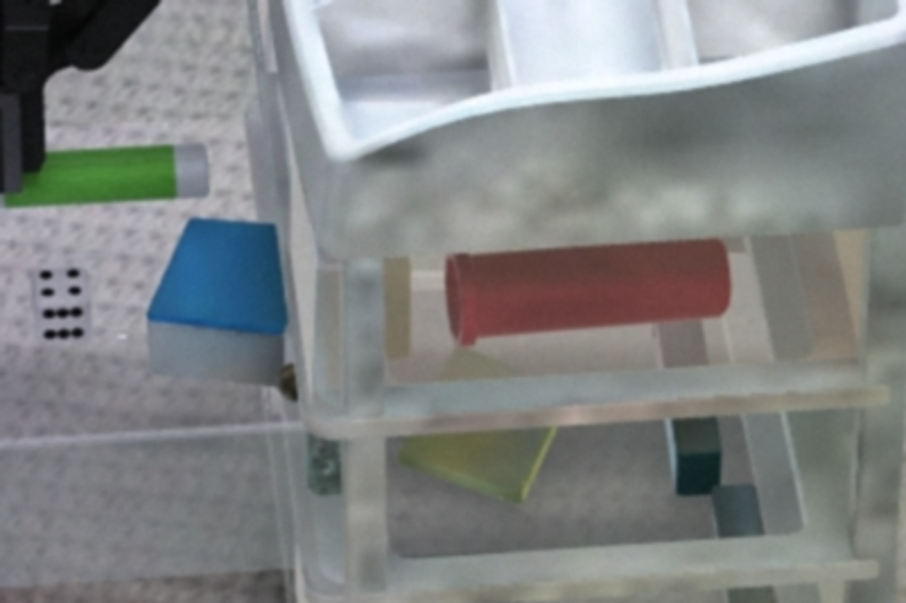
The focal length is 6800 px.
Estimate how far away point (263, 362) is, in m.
1.86
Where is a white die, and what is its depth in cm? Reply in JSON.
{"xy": [55, 308], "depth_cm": 186.1}
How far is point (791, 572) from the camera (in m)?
1.82
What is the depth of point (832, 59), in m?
1.70
